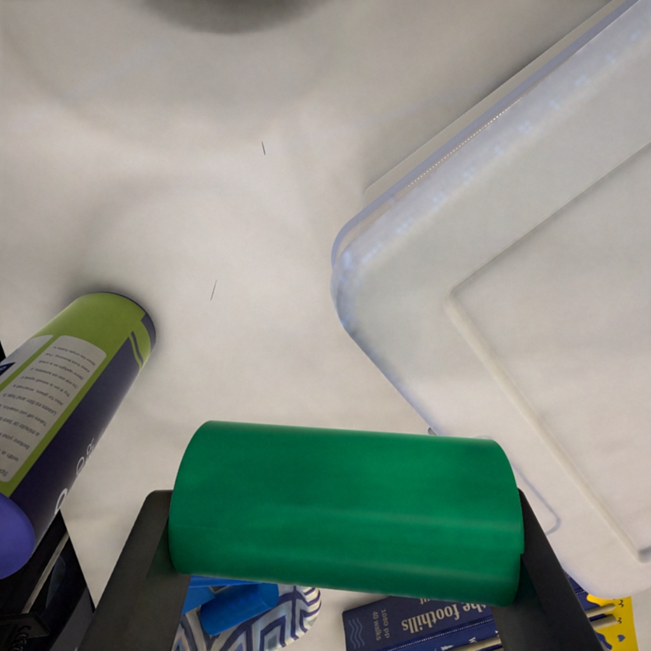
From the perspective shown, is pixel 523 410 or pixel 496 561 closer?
pixel 496 561

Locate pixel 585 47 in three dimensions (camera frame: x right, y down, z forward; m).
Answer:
(0.060, -0.065, 0.095)

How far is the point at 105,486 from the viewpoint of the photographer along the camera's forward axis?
0.30 metres

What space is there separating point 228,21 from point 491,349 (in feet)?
0.59

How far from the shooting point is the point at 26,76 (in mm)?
185

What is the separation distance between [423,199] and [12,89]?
20.4 cm

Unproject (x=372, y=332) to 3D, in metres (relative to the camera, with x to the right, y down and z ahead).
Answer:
(0.013, 0.002, 0.110)

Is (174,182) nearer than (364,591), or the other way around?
(364,591)

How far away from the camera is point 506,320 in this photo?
11.6 centimetres

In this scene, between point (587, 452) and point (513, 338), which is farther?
point (587, 452)

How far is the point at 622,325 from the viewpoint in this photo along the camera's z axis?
0.12m

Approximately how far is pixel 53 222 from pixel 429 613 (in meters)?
0.41

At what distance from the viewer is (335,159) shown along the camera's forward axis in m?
0.21

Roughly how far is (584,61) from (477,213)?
0.127 ft

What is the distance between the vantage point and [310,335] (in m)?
0.26

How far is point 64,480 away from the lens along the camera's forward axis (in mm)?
144

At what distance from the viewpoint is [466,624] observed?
34.0 cm
